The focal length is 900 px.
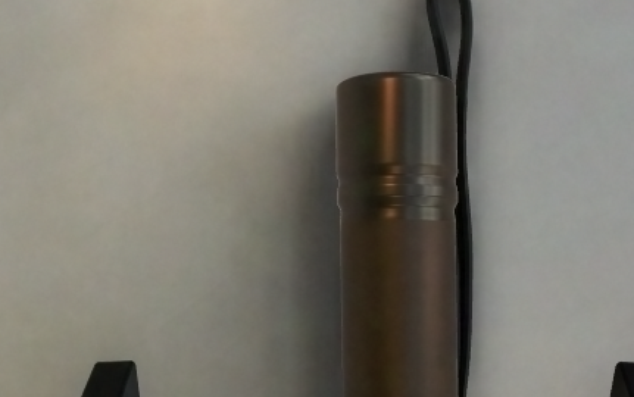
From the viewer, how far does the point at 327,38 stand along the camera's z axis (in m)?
0.217

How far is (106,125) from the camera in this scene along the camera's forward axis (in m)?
0.218

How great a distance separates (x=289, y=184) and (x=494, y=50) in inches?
2.30

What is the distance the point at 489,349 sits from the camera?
20.7cm

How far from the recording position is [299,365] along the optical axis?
0.209 meters

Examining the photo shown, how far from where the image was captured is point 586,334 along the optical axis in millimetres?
205

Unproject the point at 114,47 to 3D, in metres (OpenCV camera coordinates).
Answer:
(-0.049, -0.036, 0.220)

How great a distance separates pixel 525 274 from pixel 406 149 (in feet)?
0.152

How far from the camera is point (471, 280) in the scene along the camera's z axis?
0.203 m

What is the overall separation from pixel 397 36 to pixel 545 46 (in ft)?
0.115

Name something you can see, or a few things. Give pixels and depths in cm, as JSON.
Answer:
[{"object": "flashlight", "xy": [392, 321], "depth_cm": 18.3}]

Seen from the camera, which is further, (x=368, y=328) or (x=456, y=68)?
(x=456, y=68)

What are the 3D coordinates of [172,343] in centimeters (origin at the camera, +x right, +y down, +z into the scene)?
(-3.4, 3.4, 21.2)

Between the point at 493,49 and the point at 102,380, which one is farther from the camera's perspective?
the point at 493,49

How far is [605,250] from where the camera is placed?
20.7cm

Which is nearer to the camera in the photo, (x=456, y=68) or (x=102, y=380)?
(x=102, y=380)

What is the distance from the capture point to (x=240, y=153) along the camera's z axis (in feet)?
0.706

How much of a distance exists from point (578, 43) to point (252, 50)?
0.256 ft
